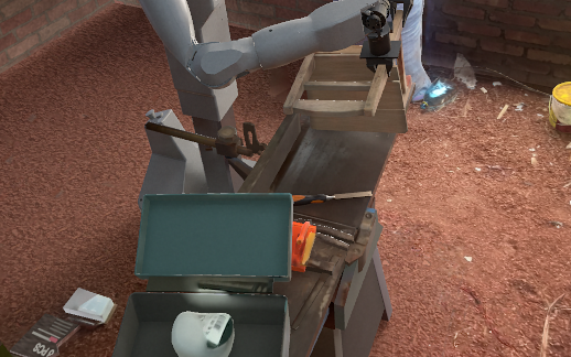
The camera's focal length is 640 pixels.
Find the distance between the point at (192,150) and the camera. Measure in m.
2.59 metres
How far away from the viewer does the teal toolbox at (187,246) sit? Measure in m.
1.66 metres
Looking at this photo, is the point at (196,183) farther from the camera than the point at (217,345)? Return a boolean.
true
Report the depth value at the point at (224,19). Measure in m.
2.12 metres
